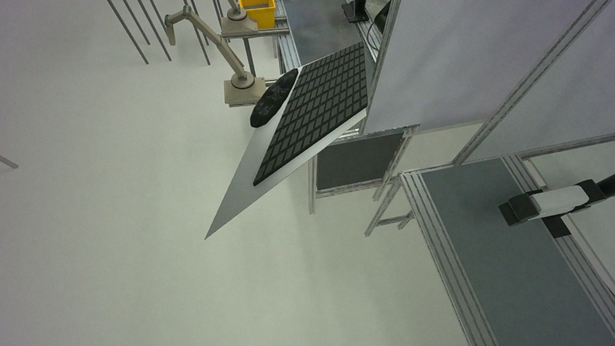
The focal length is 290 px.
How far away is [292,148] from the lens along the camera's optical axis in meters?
0.915

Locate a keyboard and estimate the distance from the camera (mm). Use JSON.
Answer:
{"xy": [331, 95], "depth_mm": 1021}

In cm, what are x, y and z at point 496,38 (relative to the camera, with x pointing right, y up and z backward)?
(66.4, 47.2, -100.4)

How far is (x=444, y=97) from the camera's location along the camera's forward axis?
1.238 meters

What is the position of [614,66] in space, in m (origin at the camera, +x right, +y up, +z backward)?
(0.944, 0.326, -0.878)

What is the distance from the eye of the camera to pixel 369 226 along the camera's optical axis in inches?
75.33

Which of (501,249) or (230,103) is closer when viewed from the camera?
(501,249)

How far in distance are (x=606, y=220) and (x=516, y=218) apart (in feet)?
1.622

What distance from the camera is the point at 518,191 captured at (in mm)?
1204

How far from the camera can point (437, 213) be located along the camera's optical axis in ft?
3.813

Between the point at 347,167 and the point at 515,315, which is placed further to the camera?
the point at 347,167

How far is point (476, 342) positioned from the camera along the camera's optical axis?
0.945 m

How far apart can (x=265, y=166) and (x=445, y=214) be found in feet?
2.517

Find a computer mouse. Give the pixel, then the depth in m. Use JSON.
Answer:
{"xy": [265, 114], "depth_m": 0.961}

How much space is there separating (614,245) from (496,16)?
0.977 meters

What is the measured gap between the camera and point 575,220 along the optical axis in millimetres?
1139

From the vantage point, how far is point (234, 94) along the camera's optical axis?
1368mm

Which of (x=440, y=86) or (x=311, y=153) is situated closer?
(x=311, y=153)

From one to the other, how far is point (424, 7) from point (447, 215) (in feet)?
2.511
